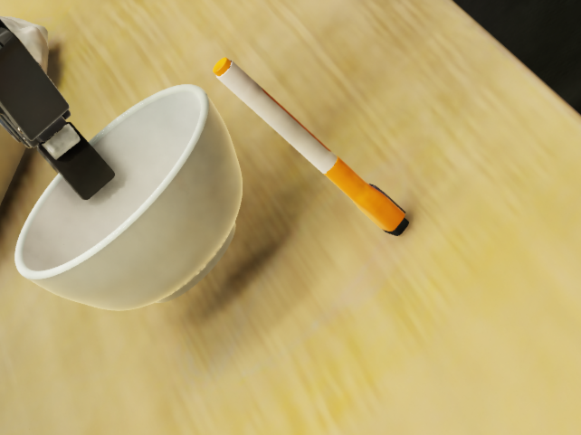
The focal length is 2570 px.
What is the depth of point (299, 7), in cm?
150.3
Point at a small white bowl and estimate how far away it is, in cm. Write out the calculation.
Location: (123, 234)
Edge pixels: (63, 297), (226, 125)
Apparent span = √((226 - 63)² + (297 - 125)²) = 237 px
Actual span ≈ 11.6 cm
Distance from the camera = focal length · actual span / apparent span = 2570 · 11.6 / 237 = 125.8 cm
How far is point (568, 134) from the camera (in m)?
1.15
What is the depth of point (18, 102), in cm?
128.3
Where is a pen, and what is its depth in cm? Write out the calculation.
Location: (271, 115)
Edge pixels: (217, 62), (332, 166)
Apparent span = √((332 - 217)² + (166 - 62)²) = 155 px
Actual span ≈ 7.4 cm
Distance from the camera = focal length · actual span / apparent span = 2570 · 7.4 / 155 = 122.7 cm
